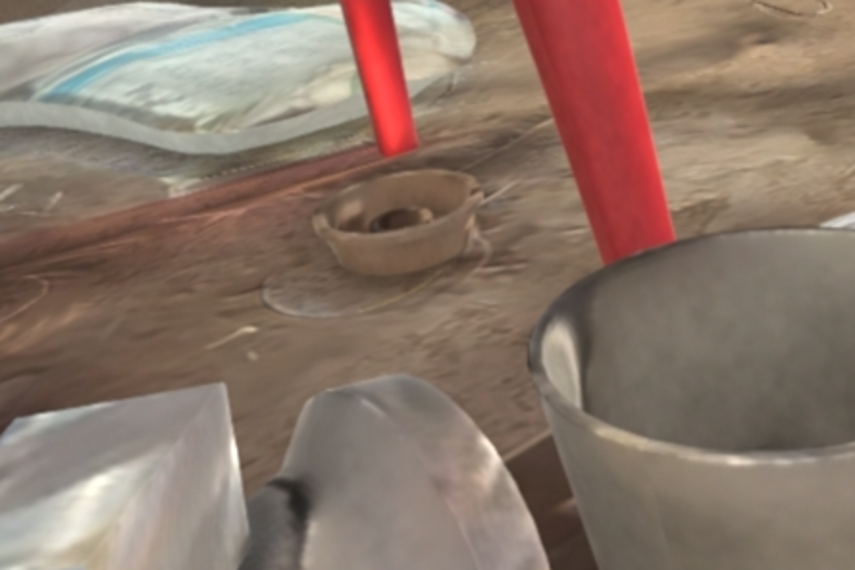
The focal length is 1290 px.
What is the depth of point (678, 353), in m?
0.753
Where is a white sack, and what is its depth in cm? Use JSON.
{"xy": [128, 56], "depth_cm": 174.7}
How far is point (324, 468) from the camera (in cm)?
56.8
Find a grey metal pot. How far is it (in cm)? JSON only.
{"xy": [796, 524], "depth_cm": 54.6}
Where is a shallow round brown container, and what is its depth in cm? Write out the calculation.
Position in the image: (414, 232)
Edge pixels: (327, 241), (481, 202)
Size in the image = √((481 − 327)² + (241 − 202)²) = 159 px
Real size ≈ 13.5 cm
Distance from the camera = focal length × real size / size in the image = 1290 × 13.5 / 159 = 109.5 cm
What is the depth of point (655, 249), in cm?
74.6
